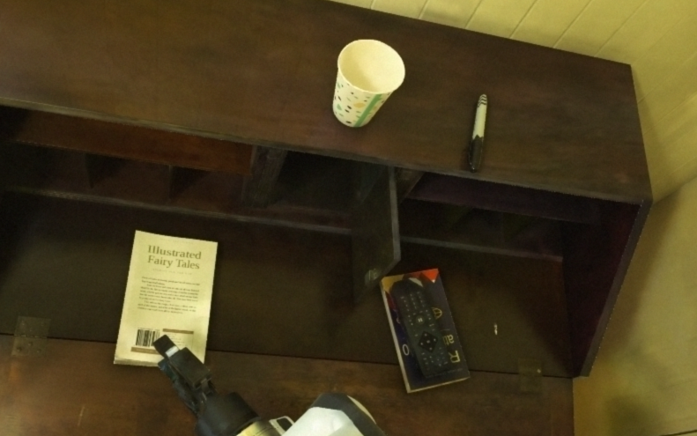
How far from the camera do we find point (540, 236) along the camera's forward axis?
4.218 feet

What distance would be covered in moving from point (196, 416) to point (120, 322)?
18.8cm

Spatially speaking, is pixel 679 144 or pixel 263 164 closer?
pixel 263 164

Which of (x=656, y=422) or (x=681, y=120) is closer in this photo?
(x=681, y=120)

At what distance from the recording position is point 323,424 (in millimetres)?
791

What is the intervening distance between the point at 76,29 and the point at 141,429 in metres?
0.570

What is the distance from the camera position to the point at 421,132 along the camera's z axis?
100.6 cm

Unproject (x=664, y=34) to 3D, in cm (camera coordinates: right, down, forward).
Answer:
(54.2, -31.4, 113.7)

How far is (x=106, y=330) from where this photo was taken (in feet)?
3.394

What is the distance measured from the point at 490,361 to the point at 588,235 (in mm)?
287

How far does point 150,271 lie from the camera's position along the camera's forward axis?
1.057 metres

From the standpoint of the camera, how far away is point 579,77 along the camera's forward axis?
3.708 feet

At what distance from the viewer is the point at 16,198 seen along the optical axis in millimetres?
1078

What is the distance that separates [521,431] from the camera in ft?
3.757

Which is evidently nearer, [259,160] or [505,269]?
[259,160]

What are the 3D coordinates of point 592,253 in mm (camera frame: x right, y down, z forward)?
(431, 62, 1183)

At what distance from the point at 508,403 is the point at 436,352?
177mm
